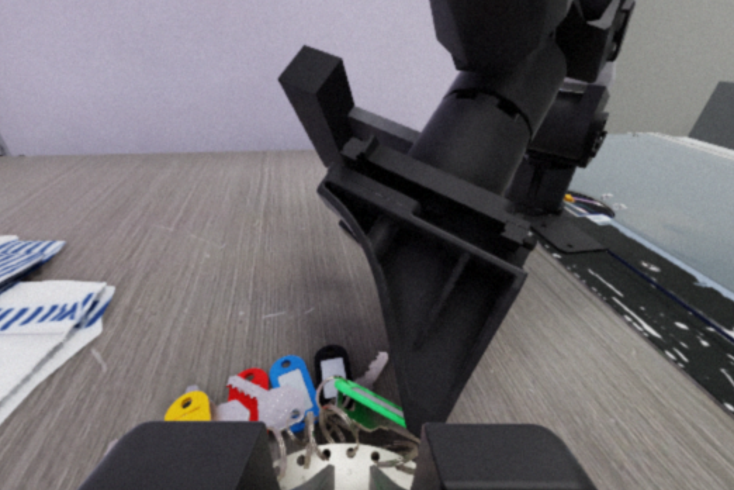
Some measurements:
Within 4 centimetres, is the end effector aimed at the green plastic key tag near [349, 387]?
Yes

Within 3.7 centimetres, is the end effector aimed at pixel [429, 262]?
No

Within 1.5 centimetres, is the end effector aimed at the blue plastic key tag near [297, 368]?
No

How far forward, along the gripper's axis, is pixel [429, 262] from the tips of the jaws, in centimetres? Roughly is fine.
Approx. 4 centimetres

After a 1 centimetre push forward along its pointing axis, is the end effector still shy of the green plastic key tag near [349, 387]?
Yes

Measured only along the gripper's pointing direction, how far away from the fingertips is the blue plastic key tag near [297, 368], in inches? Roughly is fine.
Approx. 3 inches

